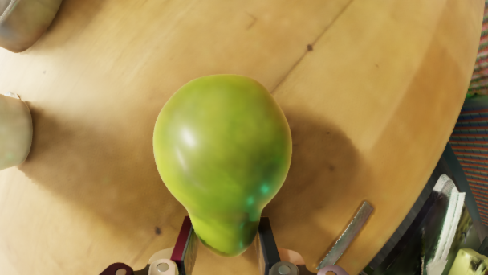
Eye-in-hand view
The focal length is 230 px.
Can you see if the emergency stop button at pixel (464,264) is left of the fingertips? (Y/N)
N

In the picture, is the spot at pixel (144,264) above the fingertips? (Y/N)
N.

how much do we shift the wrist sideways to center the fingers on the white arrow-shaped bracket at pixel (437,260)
Roughly 33.9 cm right.

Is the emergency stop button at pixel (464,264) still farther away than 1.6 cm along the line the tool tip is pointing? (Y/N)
Y

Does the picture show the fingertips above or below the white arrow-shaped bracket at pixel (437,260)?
The fingertips appear above the white arrow-shaped bracket at pixel (437,260) in the picture.

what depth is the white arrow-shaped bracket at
It's 23.7 cm away.

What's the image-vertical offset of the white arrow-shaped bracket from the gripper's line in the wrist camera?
Jog 16.1 cm down.

